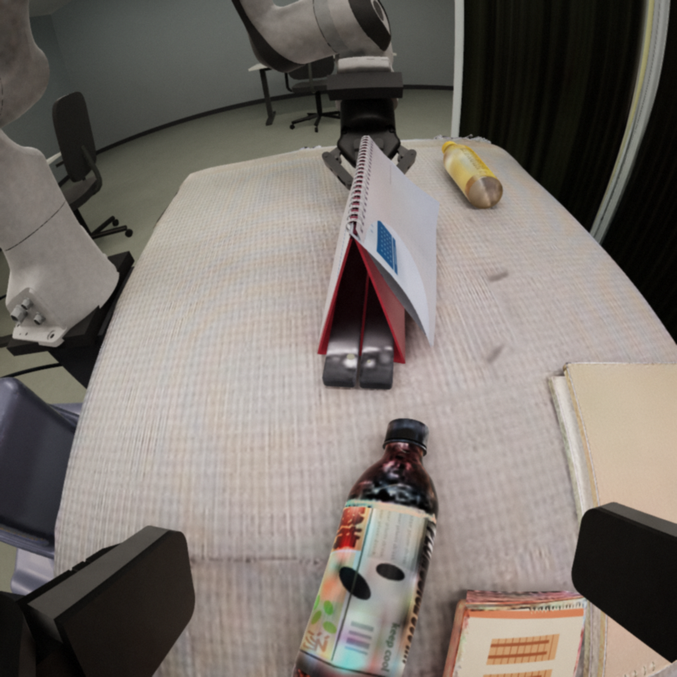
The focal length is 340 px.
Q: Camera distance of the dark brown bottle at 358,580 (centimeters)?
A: 14.6cm
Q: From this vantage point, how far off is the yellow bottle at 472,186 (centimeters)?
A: 42.9cm
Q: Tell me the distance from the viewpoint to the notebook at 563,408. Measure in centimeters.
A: 24.3cm
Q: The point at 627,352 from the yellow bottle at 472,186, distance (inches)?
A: 12.0in
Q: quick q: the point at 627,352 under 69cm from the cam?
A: Yes
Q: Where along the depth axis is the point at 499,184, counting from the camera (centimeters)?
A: 42.1cm
